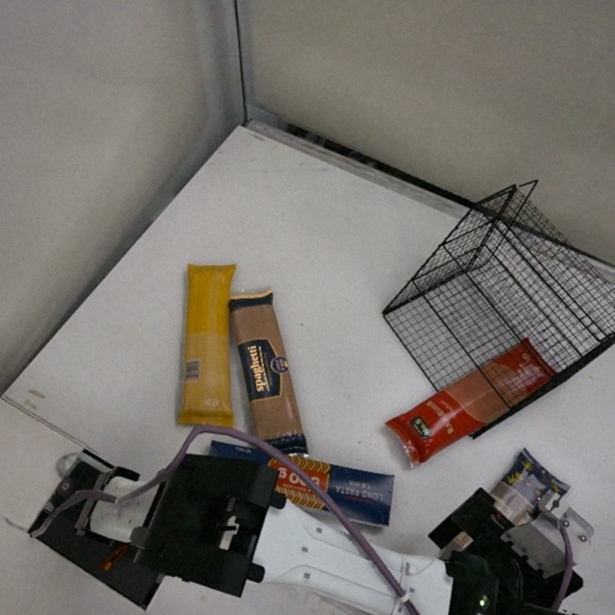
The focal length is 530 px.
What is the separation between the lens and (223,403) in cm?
82.2

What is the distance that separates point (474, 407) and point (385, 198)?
457mm

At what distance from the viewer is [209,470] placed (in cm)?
42.5

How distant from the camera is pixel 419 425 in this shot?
31.50 inches

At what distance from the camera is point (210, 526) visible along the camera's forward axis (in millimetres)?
430

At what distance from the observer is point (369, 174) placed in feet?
3.647

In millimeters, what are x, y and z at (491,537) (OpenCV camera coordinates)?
(203, 253, 583)

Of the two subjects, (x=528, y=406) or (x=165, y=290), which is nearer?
(x=528, y=406)

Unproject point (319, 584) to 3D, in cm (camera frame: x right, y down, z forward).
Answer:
(0.9, 20.8, 39.7)

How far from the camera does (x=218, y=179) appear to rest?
3.517 feet

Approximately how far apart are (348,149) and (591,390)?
706 millimetres

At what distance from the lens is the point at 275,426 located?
2.639 feet

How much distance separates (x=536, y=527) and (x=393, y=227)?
62.0 cm

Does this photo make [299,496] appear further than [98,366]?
No

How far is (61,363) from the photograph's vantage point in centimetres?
87.3

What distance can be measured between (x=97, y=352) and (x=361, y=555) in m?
0.622

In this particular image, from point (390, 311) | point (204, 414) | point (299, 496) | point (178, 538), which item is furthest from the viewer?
point (390, 311)
